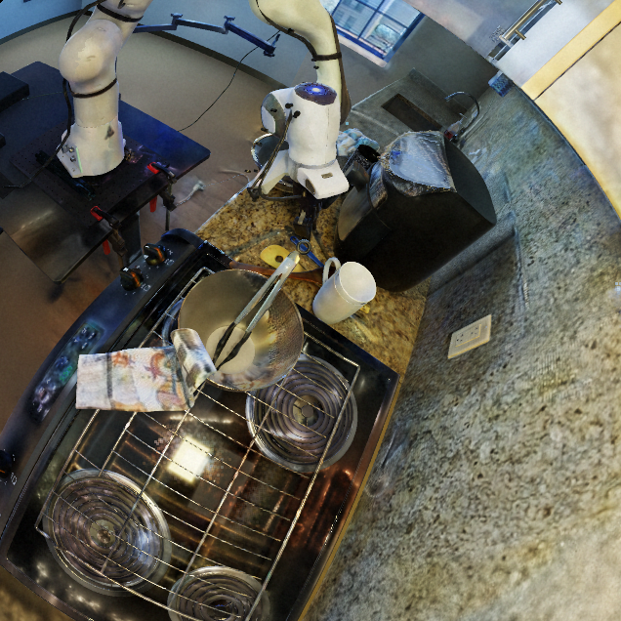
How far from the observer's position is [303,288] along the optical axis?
2.376 ft

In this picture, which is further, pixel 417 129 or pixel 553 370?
pixel 417 129

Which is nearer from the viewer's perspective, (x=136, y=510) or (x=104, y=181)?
(x=136, y=510)

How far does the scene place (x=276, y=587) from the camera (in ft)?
1.342

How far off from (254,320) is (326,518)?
0.401m

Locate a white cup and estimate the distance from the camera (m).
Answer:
[351, 283], 0.674 m

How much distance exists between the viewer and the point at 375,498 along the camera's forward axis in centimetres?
52.3

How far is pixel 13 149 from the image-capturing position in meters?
0.556

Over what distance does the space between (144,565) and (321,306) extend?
0.610 metres

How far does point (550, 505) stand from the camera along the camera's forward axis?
226mm

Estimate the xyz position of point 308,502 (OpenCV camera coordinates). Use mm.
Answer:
(-8, 359, 509)

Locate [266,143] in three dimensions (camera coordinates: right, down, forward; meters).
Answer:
(-0.131, -0.480, 0.803)

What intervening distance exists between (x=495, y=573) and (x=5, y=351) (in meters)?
1.817

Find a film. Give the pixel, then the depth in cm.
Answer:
[427, 171], 56.2 cm

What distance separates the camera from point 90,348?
1.551 ft

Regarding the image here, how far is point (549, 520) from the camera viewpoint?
213 millimetres

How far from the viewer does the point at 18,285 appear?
1.096m

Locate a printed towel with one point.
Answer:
(134,383)

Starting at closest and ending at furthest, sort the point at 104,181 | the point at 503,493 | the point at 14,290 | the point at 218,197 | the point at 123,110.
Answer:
the point at 503,493
the point at 104,181
the point at 123,110
the point at 14,290
the point at 218,197

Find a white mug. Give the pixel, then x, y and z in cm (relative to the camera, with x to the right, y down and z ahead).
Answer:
[328, 305], at (3.7, -1.1, 63.7)

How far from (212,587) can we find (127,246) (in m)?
0.947
